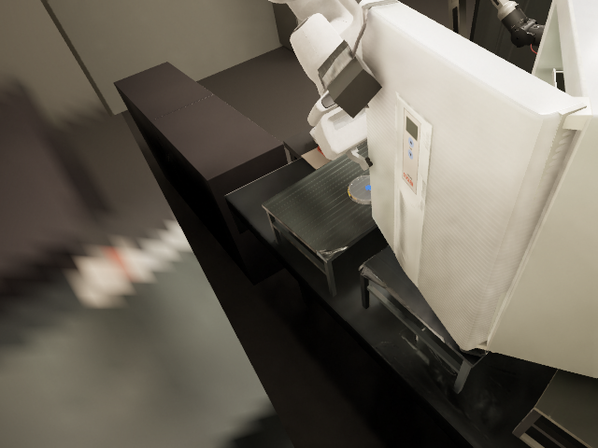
Q1. Depth order question: does the spot at [392, 325] come after the spot at [518, 78] going away from the camera?
A1. Yep.

Q2. Need depth of the spot at [328, 276] from the camera. In inches, please.
A2. 34.2

Q3. The spot at [493, 298] or the spot at [505, 386], farther from camera?
A3. spot at [505, 386]

